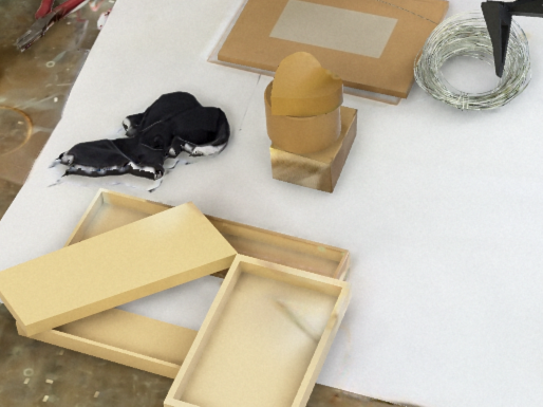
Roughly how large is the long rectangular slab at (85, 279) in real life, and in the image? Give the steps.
Real span ≈ 23.3 cm
Edges: (7, 308), (217, 231)
Apparent span = √((217 - 7)² + (308 - 231)²) = 224 px
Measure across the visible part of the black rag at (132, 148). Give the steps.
Real span ≈ 18.4 cm
Edges: (74, 175), (220, 109)
Apparent span = √((220 - 74)² + (175 - 109)²) = 160 px
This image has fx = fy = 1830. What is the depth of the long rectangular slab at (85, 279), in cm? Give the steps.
Depth = focal length · real span / apparent span = 1830 · 23.3 / 224 = 190.4 cm
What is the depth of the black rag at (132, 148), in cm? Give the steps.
Depth = focal length · real span / apparent span = 1830 · 18.4 / 160 = 210.4 cm
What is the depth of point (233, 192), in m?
2.01
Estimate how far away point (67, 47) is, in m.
2.22
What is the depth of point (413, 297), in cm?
187.9
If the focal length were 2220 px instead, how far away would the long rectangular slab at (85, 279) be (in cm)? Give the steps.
Depth = focal length · real span / apparent span = 2220 · 23.3 / 224 = 230.9 cm
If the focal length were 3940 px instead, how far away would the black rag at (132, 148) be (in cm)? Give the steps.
Depth = focal length · real span / apparent span = 3940 · 18.4 / 160 = 453.1 cm
